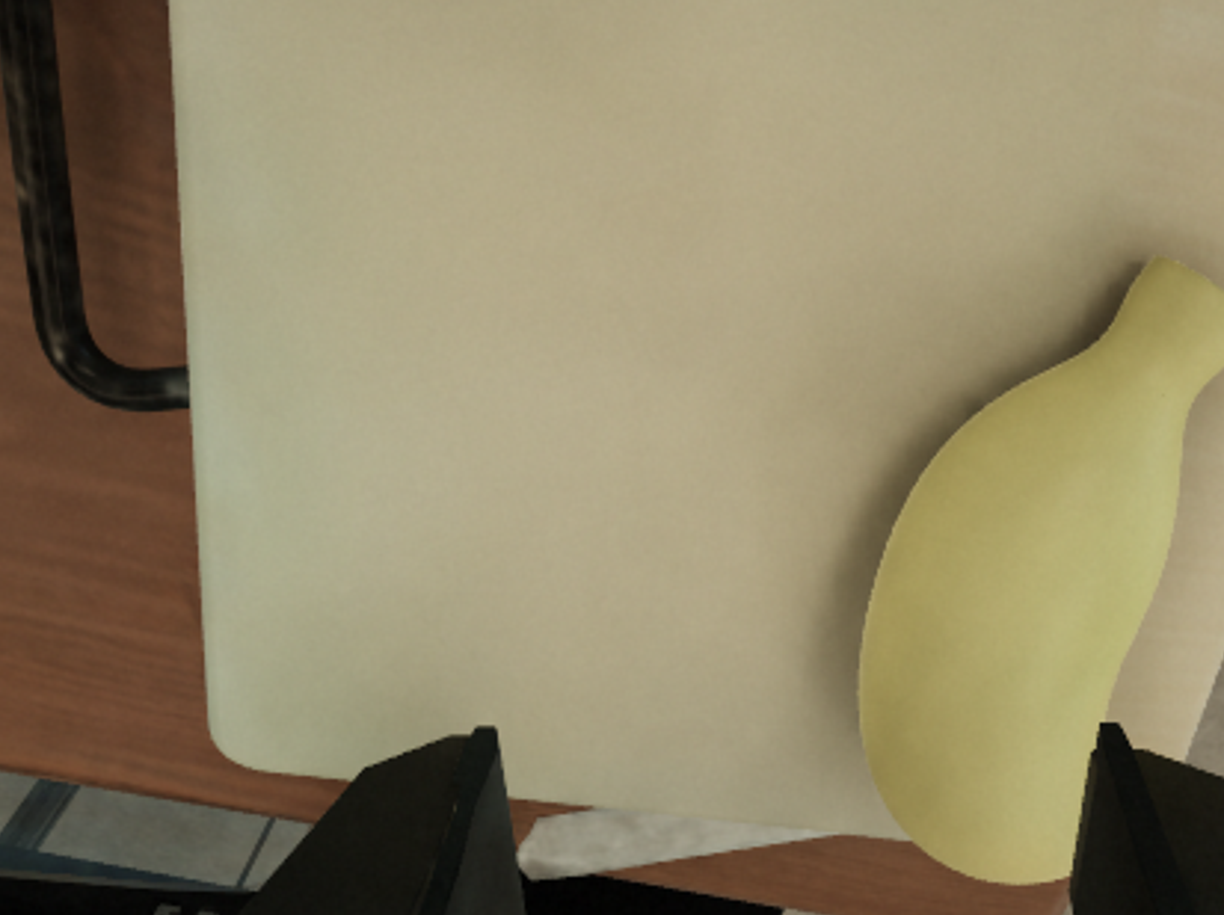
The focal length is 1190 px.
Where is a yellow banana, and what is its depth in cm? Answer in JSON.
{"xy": [991, 676], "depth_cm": 13.9}
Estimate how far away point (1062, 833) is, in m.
0.157
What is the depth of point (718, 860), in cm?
33.9
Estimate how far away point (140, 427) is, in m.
0.272
